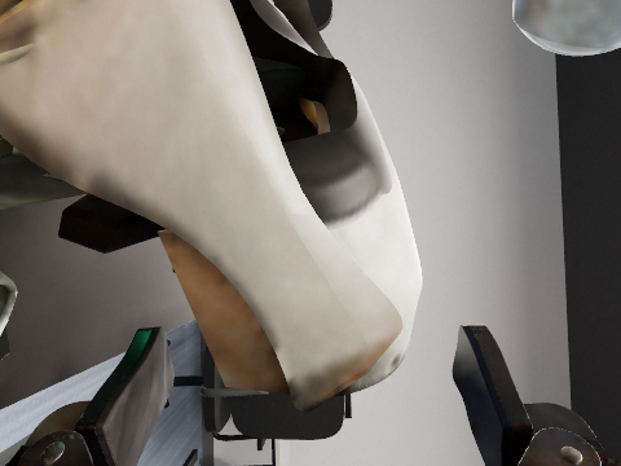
Prompt: Less than 0.23 m from the camera: is that where point 207,334 is? Answer yes or no.
Response: Yes.

Prompt: whether point 330,286 is farther from the viewer than point 392,201
Answer yes or no.
Response: No.

Prompt: How far away does point 139,351 sit from the point where this was shot? Use a full sentence.
Response: From the viewpoint of this photo, point 139,351 is 0.117 m away.

Prompt: Between point 392,201 and point 131,75, what's the distance? Use a full sentence.
Response: In the real scene, point 392,201 and point 131,75 are separated by 0.109 m, point to point.

